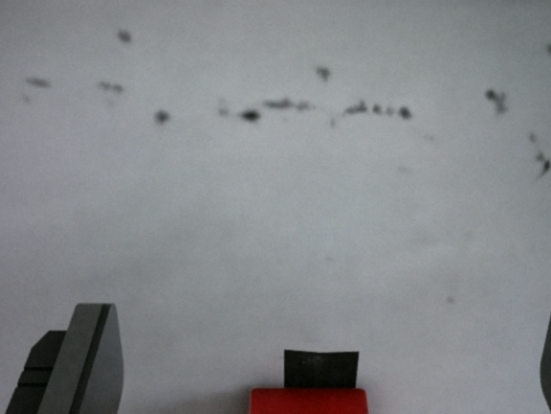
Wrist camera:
> Quick one: depth of the spot at [131, 337]?
Around 12.3 in
> depth of the spot at [470, 407]
Around 12.9 in
> What depth would a depth sensor at the camera report for the spot at [385, 261]?
Around 11.5 in
> Work out whether the spot at [199, 69] or the spot at [95, 359] is the more distant one.
The spot at [199, 69]
> 5.5 in — is the spot at [318, 194] closer than that to the camera? Yes or no?
No
